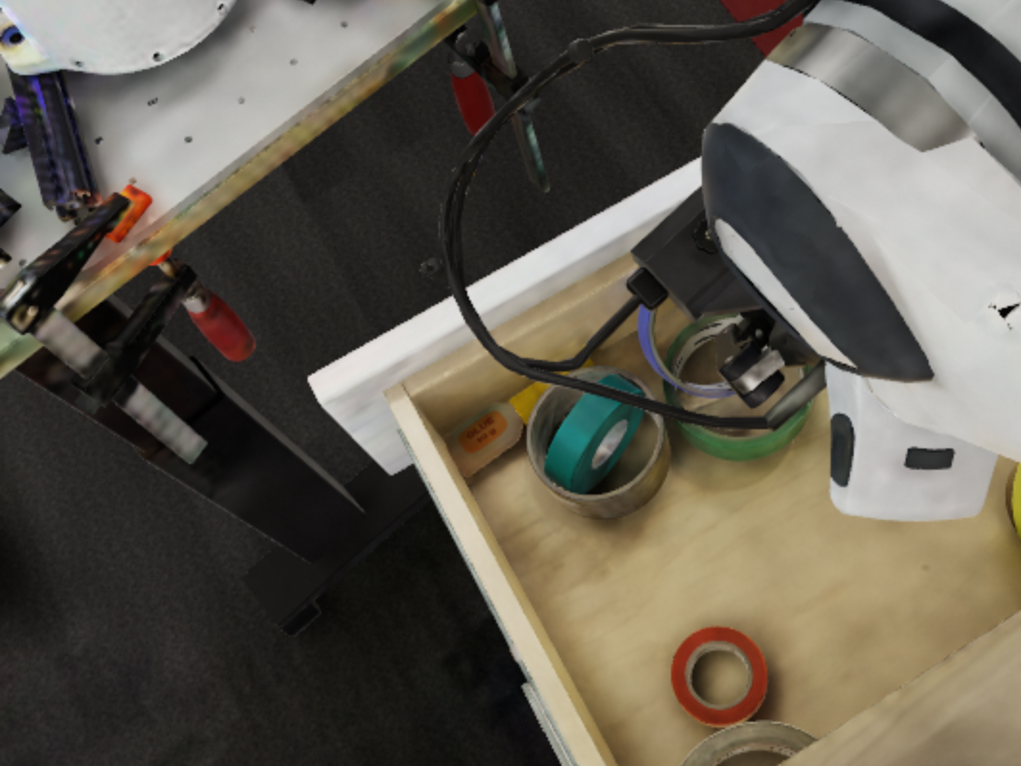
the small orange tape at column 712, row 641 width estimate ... 52 mm.
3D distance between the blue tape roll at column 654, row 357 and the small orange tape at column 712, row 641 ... 162 mm.
